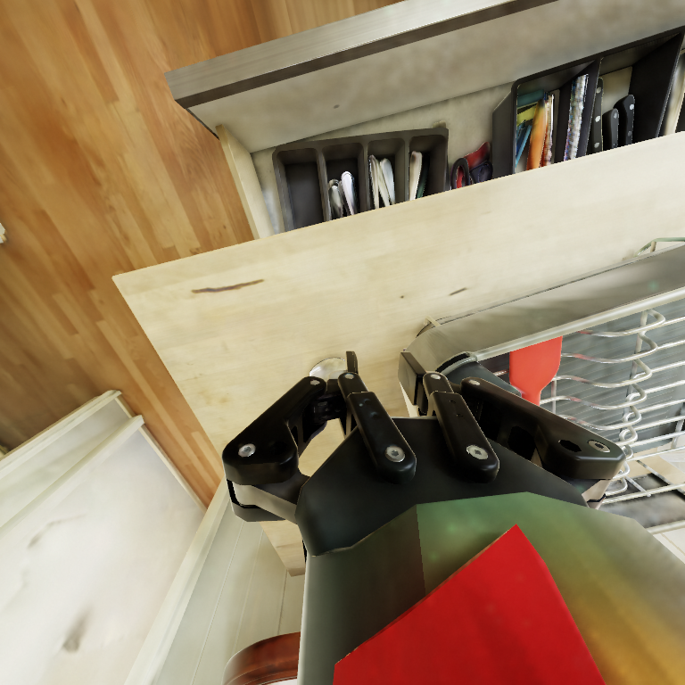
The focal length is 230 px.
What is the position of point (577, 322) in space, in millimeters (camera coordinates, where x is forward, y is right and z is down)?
(162, 166, -14)

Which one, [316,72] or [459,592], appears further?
[316,72]

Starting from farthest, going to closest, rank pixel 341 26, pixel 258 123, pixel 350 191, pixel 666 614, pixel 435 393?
pixel 350 191, pixel 258 123, pixel 341 26, pixel 435 393, pixel 666 614

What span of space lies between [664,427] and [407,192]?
1.714 ft

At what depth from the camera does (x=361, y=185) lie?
1.217ft

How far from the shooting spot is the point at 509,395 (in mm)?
108

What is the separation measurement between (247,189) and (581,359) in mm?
486

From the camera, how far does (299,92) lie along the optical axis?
0.838 ft

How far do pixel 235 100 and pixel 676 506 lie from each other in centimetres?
70.5

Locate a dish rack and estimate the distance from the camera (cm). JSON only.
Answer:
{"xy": [552, 312], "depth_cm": 18.2}

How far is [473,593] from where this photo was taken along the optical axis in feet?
0.089

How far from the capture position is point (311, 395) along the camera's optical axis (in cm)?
10.8

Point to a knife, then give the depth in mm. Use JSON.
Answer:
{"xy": [613, 136], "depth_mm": 354}

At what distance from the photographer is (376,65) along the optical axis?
244mm

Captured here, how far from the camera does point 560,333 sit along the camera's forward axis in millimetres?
163

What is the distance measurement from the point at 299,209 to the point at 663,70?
53.6 centimetres

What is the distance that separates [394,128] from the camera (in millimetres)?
362

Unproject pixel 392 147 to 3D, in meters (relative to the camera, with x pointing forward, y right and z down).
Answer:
(0.353, 0.077, -0.299)

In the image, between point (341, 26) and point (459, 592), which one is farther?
point (341, 26)
